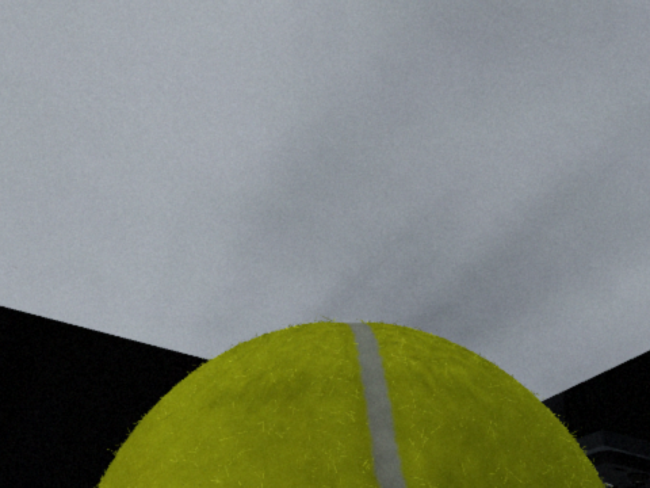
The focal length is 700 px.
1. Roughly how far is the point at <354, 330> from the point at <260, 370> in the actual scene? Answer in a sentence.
I get 1.3 centimetres.
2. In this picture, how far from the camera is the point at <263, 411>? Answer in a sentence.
I'd say 6.8 centimetres.
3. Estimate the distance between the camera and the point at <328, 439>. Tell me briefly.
Looks like 6.4 centimetres.
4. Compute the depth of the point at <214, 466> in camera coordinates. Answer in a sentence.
The camera is 6.5 centimetres from the point at <214, 466>.
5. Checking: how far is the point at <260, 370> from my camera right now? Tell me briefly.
About 7.4 centimetres.
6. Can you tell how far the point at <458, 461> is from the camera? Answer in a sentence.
I'd say 6.4 centimetres.
